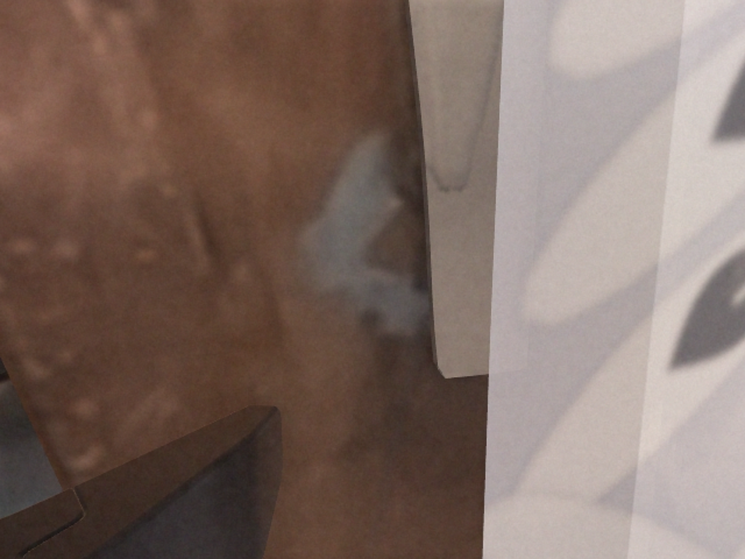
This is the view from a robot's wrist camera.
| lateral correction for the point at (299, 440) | left |
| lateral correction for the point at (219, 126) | left |
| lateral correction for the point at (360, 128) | left |
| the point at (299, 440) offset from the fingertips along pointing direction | 2.0 cm |
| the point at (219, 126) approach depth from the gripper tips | 1.6 cm |
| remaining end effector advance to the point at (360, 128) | 2.4 cm |
